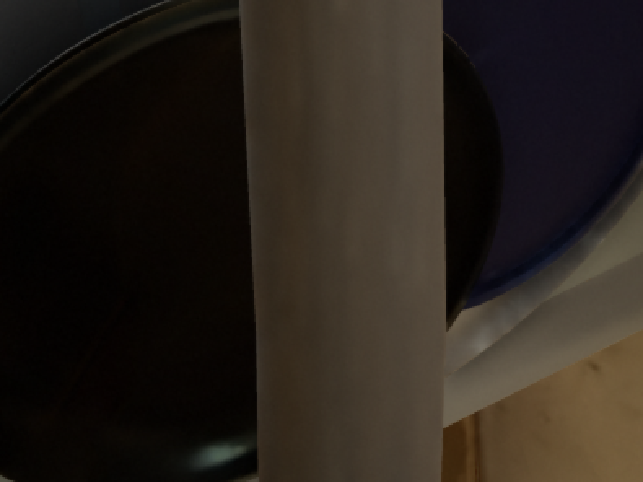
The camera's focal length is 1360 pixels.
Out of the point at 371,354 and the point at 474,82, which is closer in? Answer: the point at 371,354
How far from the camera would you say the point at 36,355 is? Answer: 45.8 centimetres
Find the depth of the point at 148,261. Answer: 45.5 centimetres
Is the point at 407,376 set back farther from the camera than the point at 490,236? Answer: no
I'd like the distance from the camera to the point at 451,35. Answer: 46.7 centimetres
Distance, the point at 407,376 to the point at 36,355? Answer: 35.5 centimetres
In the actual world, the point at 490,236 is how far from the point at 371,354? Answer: 37.0 centimetres
